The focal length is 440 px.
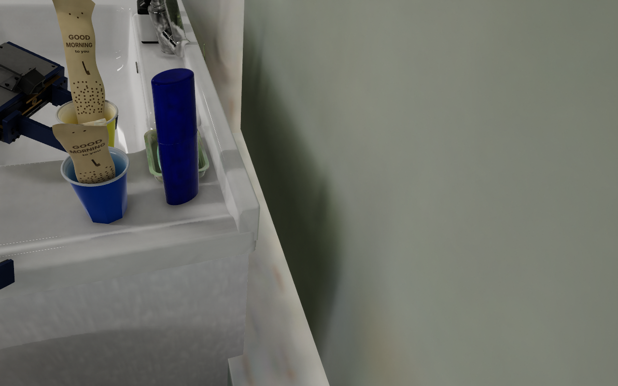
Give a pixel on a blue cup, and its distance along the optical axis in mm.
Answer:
(107,204), 537 mm

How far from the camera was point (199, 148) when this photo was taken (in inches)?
26.64

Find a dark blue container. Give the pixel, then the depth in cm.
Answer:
[174,100], 49.7 cm

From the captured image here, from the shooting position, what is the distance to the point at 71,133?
0.418 metres

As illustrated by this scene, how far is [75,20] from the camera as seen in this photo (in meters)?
0.556

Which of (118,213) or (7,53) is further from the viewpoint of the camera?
(7,53)

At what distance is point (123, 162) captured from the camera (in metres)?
0.554

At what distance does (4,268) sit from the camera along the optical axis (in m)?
0.407

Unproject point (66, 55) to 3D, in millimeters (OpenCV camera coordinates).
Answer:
(-310, -176, 564)

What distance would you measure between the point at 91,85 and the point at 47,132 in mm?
82

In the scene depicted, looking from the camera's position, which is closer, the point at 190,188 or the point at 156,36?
the point at 190,188

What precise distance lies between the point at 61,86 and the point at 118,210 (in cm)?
21.1

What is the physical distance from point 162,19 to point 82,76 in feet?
1.024

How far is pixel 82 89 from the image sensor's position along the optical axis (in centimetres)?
58.0

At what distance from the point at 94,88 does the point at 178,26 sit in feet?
0.910

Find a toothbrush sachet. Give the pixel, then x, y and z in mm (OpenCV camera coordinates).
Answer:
[94, 144], at (-218, -50, 447)

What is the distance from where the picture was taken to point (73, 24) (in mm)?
555

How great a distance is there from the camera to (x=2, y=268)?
40.5 cm

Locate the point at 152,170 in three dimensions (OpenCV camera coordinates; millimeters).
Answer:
(-220, -32, 618)

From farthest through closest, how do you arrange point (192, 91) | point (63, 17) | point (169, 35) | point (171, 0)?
point (169, 35)
point (171, 0)
point (63, 17)
point (192, 91)
